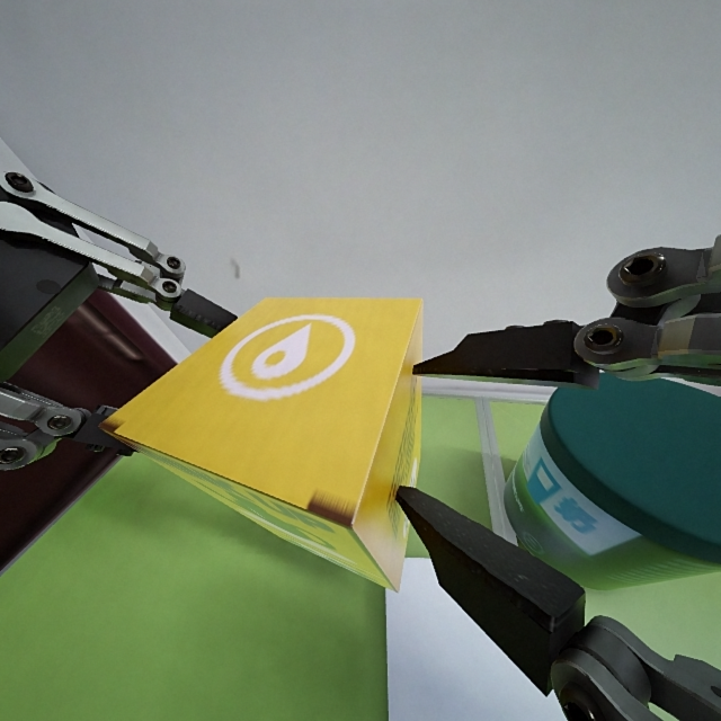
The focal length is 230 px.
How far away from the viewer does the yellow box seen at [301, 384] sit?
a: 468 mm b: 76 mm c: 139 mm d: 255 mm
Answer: b
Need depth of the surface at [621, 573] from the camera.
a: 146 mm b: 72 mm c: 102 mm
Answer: a
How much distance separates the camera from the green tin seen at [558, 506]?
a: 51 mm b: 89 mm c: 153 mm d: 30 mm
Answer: c
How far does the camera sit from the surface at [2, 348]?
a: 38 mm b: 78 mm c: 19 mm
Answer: b
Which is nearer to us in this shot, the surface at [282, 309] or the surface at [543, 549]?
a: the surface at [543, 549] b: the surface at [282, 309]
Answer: b
